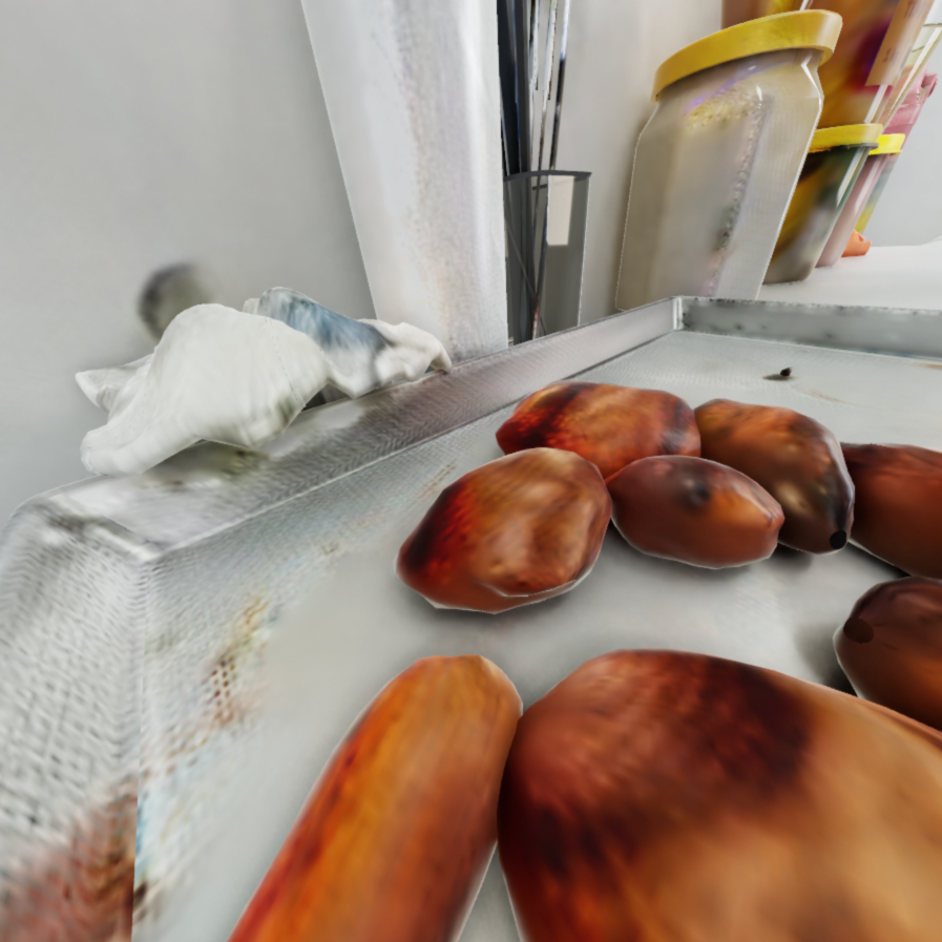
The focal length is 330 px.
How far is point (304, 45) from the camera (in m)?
0.160
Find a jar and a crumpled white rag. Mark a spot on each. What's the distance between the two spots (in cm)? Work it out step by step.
Jar: pixel (704, 163), depth: about 25.6 cm
Crumpled white rag: pixel (214, 393), depth: about 9.4 cm
Gap across the image: about 32.5 cm
Depth gap = 25.6 - 9.4 = 16.2 cm
Distance = sqrt(gap across the image^2 + depth gap^2) = sqrt(32.5^2 + 16.2^2) = 36.3 cm
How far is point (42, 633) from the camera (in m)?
0.070
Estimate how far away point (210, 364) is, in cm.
9.4
